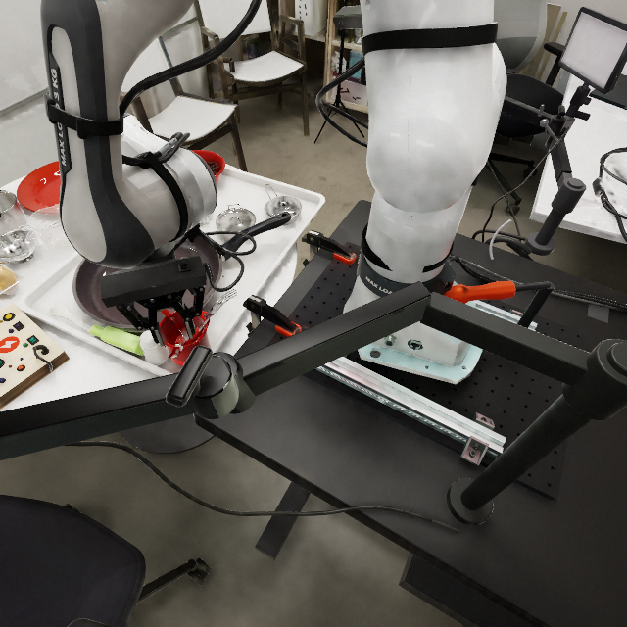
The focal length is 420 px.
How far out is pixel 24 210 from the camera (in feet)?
3.70

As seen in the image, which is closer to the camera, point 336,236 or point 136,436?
point 336,236

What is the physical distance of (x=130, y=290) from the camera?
1.762 feet

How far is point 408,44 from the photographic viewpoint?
1.083ft

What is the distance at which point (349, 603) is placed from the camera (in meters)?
1.21

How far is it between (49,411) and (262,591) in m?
1.24

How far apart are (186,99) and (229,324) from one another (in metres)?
1.88

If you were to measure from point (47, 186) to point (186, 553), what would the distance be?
114.4 cm

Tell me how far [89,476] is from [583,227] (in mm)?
1697

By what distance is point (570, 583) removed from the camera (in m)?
0.50

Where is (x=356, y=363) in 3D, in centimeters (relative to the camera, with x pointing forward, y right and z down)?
(64.1, 6.4, 7.6)

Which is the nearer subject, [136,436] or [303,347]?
[303,347]

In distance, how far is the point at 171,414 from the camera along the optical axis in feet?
0.83

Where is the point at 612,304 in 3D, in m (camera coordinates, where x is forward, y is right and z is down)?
(0.763, 0.540, -0.017)

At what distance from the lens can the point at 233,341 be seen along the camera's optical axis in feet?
2.90

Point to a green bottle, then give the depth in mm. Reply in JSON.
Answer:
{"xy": [107, 334], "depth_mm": 829}

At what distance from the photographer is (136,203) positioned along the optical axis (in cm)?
42.8

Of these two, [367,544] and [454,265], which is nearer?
[454,265]
